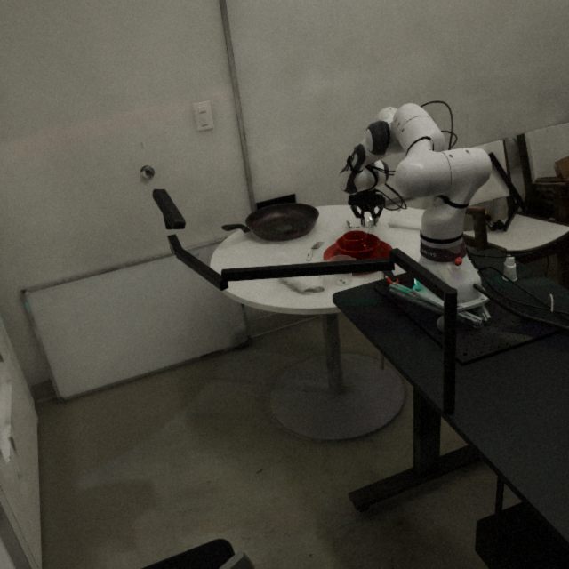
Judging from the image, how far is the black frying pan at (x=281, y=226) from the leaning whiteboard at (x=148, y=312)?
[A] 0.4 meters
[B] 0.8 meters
[B] 0.8 meters
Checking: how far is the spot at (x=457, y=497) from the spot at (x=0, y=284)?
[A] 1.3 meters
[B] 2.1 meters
[B] 2.1 meters
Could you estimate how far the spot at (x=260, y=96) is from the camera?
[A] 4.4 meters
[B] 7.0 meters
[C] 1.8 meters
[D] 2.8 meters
[D] 2.8 meters
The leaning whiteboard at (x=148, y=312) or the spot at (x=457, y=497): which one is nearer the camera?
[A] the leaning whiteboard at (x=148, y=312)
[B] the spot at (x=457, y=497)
[B] the spot at (x=457, y=497)
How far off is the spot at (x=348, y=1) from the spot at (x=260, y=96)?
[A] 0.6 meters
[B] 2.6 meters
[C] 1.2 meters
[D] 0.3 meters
[A] 0.6 meters
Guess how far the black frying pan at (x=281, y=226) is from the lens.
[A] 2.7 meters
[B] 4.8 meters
[A] 2.7 meters
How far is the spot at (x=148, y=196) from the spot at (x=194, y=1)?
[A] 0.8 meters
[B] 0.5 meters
[A] 0.8 meters
